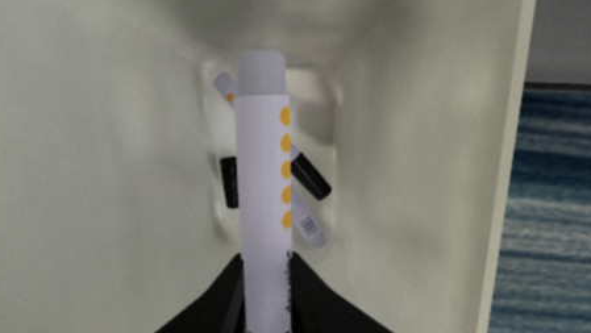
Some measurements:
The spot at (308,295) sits 75 millimeters from the camera.
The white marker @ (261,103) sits 90 millimeters from the camera.
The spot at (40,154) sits 103 millimeters from the camera.
